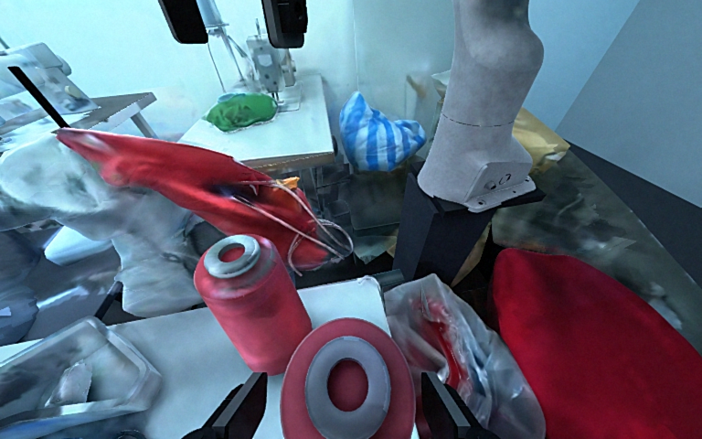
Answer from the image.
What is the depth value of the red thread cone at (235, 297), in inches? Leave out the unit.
5.4
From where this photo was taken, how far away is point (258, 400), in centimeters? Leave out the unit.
10.4
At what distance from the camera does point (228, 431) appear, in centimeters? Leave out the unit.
7.9
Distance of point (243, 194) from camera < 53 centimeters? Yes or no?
Yes.
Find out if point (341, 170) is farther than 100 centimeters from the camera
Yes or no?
Yes.
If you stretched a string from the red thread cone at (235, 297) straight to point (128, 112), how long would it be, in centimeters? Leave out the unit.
145.4
